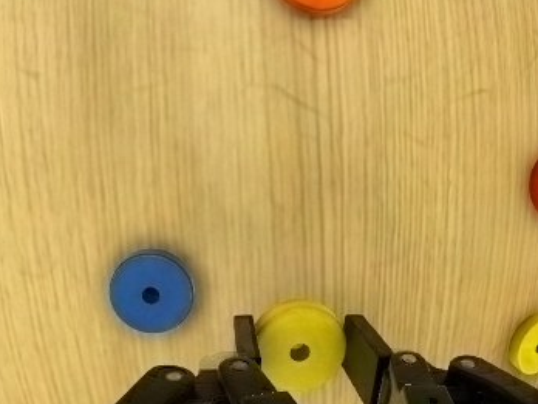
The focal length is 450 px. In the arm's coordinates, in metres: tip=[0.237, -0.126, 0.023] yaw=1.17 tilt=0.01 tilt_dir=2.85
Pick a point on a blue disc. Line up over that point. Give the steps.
Blue disc: pixel (169, 297)
Where the gripper would land: (282, 303)
Error right in the picture ≈ -0.052 m
Error up in the picture ≈ 0.007 m
Picture right, in the arm's axes = (cos(yaw), sin(yaw)) = (cos(1.17), sin(1.17)) = (0.390, 0.921)
Picture up, in the arm's axes = (-sin(yaw), cos(yaw)) = (-0.921, 0.390)
Move = error right × picture right + error up × picture up = -0.052 × (0.390, 0.921) + 0.007 × (-0.921, 0.390) = (-0.027, -0.045) m
Goal = tip + move = (0.237, -0.126) + (-0.027, -0.045) = (0.210, -0.171) m
Length of the move = √((-0.027)² + (-0.045)²) = 0.052 m
Lined up before the move (within 0.02 m)? 0.052 ≥ 0.02, so no
